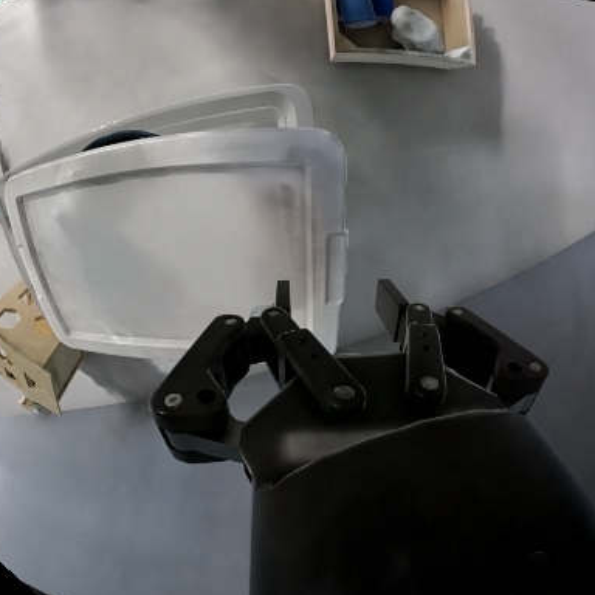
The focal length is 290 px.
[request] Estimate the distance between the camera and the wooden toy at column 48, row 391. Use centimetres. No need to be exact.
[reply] 29
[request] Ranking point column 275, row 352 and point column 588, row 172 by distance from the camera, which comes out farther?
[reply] point column 588, row 172
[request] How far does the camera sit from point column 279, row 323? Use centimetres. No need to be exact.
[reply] 12
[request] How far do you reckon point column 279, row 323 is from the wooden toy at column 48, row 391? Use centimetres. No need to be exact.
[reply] 42
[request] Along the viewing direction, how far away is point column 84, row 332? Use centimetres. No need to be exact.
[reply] 26
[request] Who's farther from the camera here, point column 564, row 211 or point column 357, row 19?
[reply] point column 564, row 211
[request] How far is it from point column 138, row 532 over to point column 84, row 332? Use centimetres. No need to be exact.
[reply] 30
